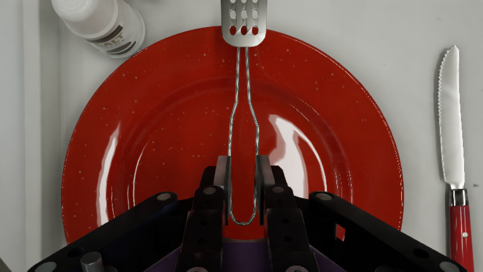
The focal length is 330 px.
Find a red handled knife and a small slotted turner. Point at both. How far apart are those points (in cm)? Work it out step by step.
Red handled knife: at (449, 106), depth: about 25.3 cm
Small slotted turner: at (226, 11), depth: about 18.7 cm
Offset across the image: about 17.6 cm
Depth offset = 25.3 - 18.7 = 6.6 cm
Straight-line distance = sqrt(offset across the image^2 + depth offset^2) = sqrt(17.6^2 + 6.6^2) = 18.8 cm
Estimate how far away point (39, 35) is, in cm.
24.7
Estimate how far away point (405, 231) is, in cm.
26.4
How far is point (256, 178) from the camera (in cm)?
16.3
